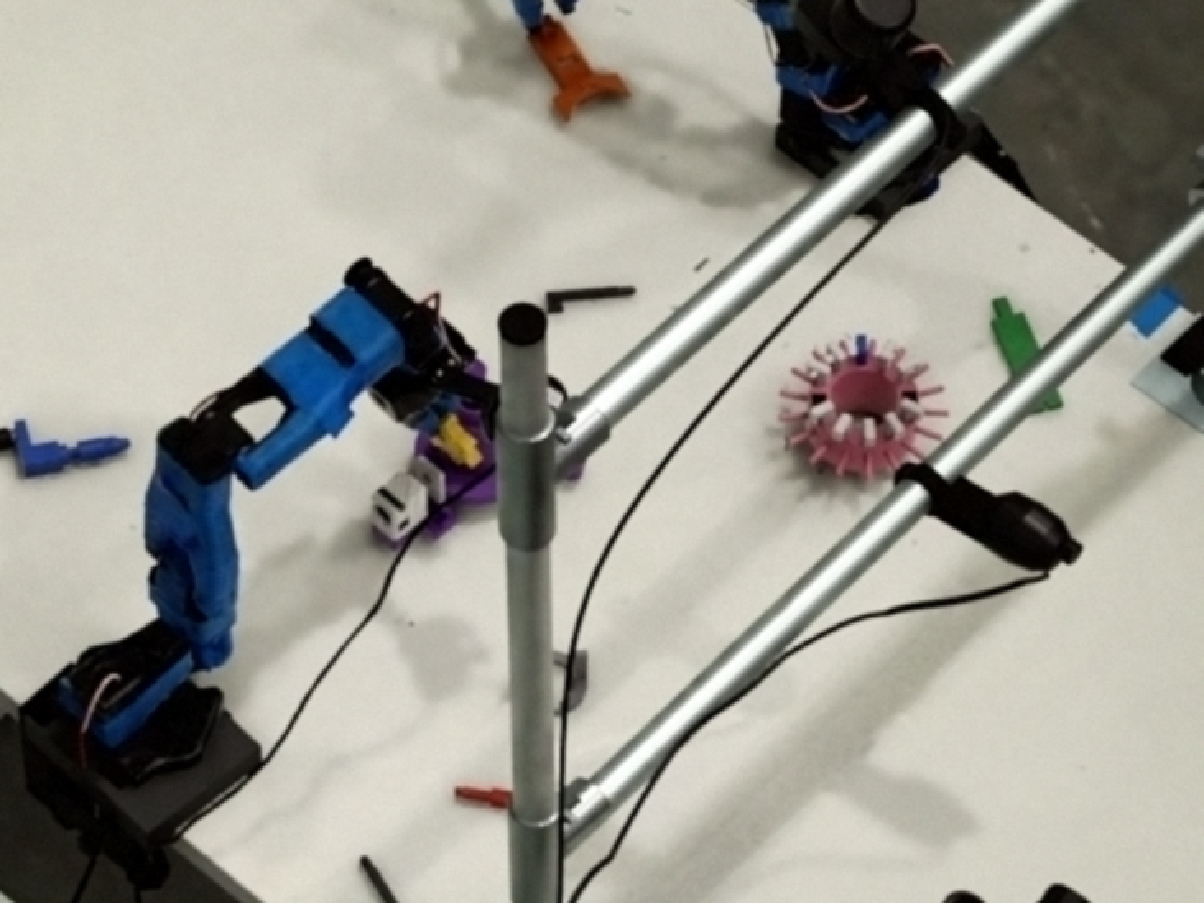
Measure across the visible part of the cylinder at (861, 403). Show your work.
Real span ≈ 9.1 cm
Edge pixels: (838, 343), (887, 471)
Span in the image = √((887 − 838)² + (471 − 343)²) = 137 px
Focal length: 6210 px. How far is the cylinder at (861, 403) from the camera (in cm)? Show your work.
Distance from the camera = focal length × real span ÷ span in the image = 6210 × 9.1 ÷ 137 = 412.5 cm
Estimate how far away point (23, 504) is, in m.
4.140
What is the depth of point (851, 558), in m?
3.795
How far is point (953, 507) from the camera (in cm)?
381.9
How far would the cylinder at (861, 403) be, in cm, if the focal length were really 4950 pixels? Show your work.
Distance from the camera = focal length × real span ÷ span in the image = 4950 × 9.1 ÷ 137 = 328.8 cm
